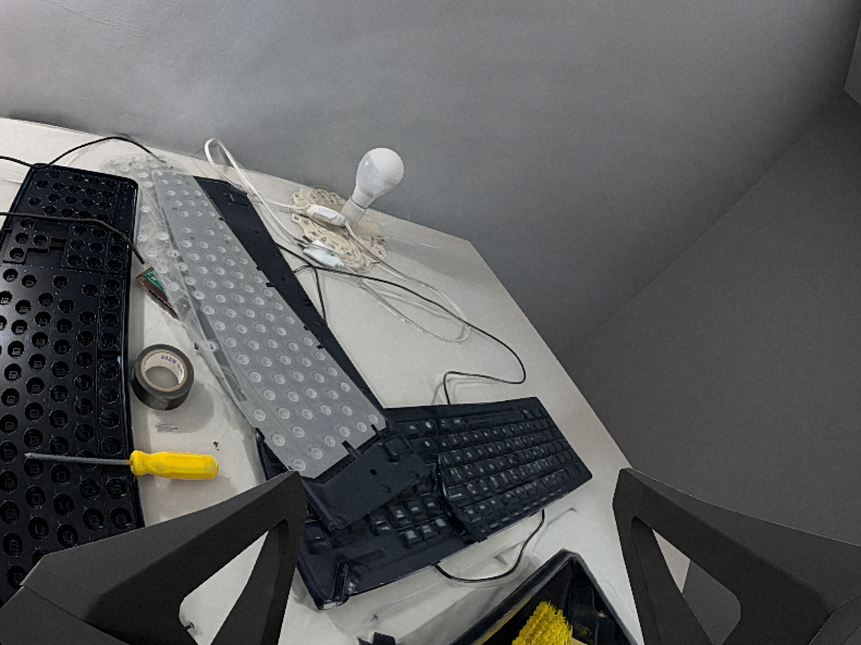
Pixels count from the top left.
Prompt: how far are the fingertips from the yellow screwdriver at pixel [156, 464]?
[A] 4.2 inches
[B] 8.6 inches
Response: B

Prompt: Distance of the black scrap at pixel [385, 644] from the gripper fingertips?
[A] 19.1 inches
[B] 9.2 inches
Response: B

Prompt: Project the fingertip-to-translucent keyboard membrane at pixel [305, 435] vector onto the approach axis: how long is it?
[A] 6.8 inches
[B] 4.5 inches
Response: A

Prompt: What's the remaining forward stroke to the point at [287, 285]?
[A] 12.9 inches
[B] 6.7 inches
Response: A

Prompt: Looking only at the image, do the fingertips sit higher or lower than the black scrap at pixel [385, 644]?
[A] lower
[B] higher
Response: B

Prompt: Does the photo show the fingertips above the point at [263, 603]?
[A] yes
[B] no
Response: A

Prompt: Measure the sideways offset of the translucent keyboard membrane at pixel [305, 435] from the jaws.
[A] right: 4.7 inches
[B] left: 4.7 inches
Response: B

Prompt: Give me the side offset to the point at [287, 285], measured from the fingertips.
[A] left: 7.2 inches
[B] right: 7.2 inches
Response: A

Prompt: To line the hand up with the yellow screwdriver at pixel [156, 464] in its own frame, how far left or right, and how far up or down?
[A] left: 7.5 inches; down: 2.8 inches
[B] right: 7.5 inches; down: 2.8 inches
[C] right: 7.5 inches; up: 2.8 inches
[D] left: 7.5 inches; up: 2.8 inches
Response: A

